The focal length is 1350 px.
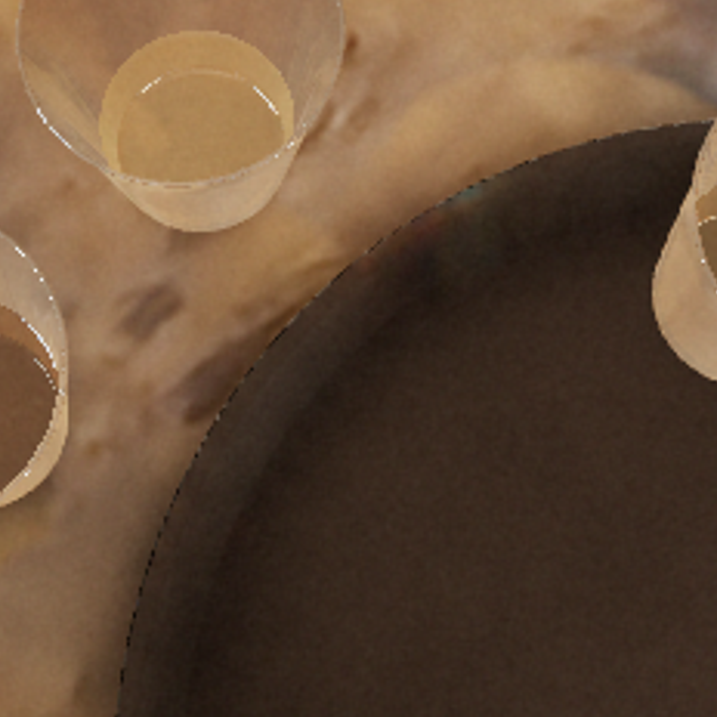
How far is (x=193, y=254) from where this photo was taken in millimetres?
390

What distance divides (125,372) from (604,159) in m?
0.147

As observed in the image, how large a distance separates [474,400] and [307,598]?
73 millimetres

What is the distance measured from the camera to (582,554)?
377 millimetres

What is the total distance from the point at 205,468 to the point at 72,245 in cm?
8.3

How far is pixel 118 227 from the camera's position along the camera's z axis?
390 mm

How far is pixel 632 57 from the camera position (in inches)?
16.08

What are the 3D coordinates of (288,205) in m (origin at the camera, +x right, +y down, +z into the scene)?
(-0.021, -0.045, 0.394)

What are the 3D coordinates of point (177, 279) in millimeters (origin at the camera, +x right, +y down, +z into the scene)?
(-53, -23, 388)

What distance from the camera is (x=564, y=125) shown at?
40.3cm

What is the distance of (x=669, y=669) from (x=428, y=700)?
0.066 m

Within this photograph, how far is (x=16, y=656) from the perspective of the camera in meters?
0.366

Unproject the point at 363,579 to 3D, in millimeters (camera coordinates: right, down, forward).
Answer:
(1, 61, 373)

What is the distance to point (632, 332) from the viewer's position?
1.279 ft

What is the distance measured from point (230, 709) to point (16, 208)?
0.156 m

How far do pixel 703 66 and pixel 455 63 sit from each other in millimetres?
73

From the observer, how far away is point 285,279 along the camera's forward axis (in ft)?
1.279

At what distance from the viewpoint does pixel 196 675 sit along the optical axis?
36.4cm

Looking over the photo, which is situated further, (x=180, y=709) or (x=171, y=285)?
(x=171, y=285)
